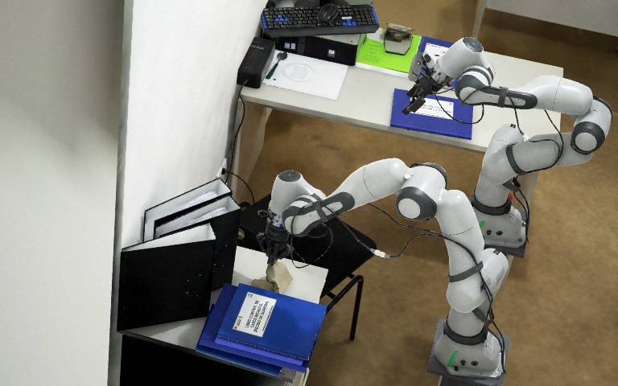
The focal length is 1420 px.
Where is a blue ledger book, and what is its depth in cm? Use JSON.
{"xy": [257, 327], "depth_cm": 436.4}
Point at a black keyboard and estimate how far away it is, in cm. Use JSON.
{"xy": [281, 18], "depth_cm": 545.5}
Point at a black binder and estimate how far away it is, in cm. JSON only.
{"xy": [183, 268], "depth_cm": 432.5}
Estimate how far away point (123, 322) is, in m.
4.40
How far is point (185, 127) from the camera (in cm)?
463.6
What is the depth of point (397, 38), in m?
5.62
